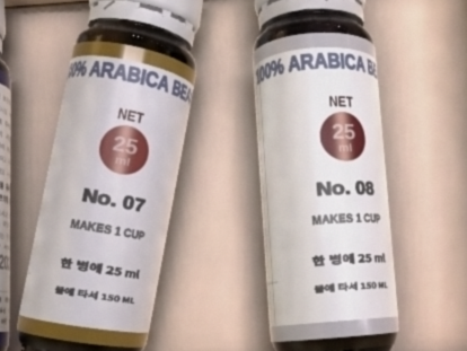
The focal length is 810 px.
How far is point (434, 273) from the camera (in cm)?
16.3
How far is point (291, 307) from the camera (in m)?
0.143
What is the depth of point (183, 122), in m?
0.159
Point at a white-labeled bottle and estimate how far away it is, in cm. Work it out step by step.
Position in the image: (148, 98)
Opposite edges: (46, 182), (171, 207)
Size in pixels = sqrt((171 - 46)^2 + (207 - 182)^2) = 127 px
Real size ≈ 2.3 cm
Distance = focal length * real size / size in pixels = 810 * 2.3 / 127 = 14.7 cm
